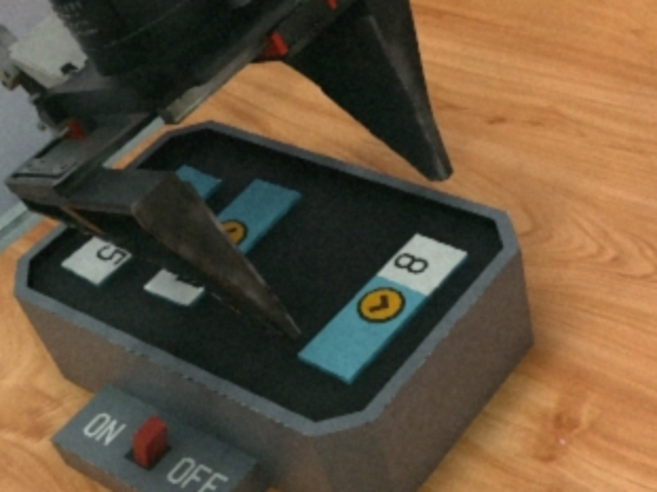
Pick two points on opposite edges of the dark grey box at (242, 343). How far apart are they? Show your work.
Physical size ≈ 21.0 cm
Endpoints: (15, 273), (477, 417)
Size in pixels = √((477 − 15)² + (417 − 273)²) = 484 px
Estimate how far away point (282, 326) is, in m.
0.410
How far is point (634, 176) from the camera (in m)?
0.545
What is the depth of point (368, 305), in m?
0.442
